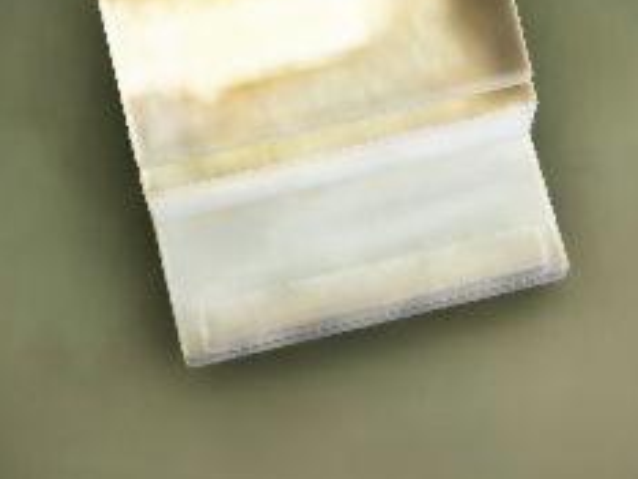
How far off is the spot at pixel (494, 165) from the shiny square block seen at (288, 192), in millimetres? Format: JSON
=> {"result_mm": 23}
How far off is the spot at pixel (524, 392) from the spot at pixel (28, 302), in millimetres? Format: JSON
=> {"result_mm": 56}
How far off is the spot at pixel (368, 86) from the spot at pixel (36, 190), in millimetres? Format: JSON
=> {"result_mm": 41}
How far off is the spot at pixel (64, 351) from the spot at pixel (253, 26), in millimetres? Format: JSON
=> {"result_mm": 42}
